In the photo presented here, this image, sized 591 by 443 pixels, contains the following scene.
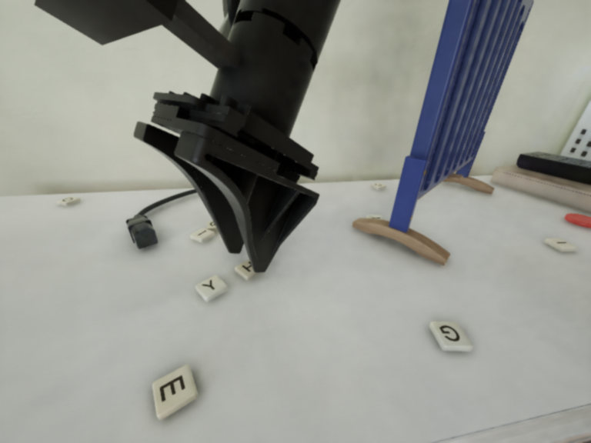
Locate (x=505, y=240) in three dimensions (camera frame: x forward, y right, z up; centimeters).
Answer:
(26.4, 23.7, -2.1)

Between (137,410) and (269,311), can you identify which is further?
(269,311)

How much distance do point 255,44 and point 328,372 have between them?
189 mm

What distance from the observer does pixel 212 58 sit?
12.9cm

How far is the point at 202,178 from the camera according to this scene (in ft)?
0.56

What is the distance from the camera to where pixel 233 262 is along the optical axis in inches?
8.72

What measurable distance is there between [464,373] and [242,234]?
160 mm

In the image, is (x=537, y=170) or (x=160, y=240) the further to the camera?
(x=537, y=170)

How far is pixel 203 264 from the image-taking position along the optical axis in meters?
0.22

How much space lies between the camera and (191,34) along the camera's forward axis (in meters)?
0.11

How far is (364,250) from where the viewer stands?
243mm

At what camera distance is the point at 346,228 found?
11.03 inches

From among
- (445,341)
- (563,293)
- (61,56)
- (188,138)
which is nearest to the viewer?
(188,138)

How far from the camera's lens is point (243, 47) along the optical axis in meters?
0.13

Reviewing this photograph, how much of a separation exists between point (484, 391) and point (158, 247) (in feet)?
0.91

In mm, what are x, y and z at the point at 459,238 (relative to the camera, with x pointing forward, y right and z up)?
(265, 186, -20)

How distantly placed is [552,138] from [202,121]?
29.13 inches
